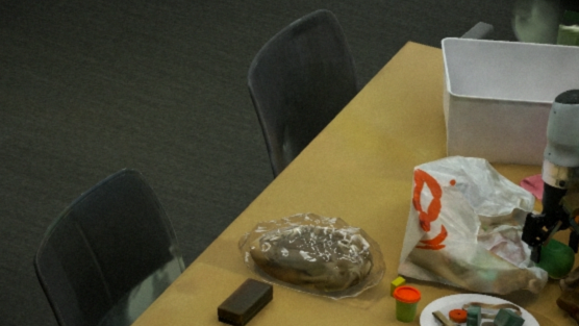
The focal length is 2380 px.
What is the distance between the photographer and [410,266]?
4563mm

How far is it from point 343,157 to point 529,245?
60.0 centimetres

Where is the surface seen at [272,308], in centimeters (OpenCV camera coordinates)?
(-3.2, 27.2, 443.2)

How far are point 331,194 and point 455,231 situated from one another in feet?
1.35

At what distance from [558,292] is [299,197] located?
585 millimetres

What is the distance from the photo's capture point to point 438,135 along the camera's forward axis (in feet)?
16.78

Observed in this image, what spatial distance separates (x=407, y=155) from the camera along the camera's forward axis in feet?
16.48

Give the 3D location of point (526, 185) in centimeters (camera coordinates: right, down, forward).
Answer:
(49.1, 4.7, 493.3)

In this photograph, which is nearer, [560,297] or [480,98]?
[560,297]

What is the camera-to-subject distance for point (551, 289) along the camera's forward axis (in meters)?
4.58

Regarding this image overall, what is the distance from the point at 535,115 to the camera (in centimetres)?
495.7

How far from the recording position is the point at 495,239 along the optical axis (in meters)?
4.70

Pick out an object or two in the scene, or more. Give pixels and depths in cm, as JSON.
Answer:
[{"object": "dark rectangular block", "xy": [244, 312], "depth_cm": 435.6}, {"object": "white plastic bag", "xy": [461, 215], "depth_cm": 458.6}]

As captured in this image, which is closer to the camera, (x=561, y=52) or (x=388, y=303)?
(x=388, y=303)

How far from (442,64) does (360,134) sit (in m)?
0.43

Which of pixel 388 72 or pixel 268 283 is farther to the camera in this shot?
pixel 388 72

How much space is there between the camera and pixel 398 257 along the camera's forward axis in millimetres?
4638

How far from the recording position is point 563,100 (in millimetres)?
4431
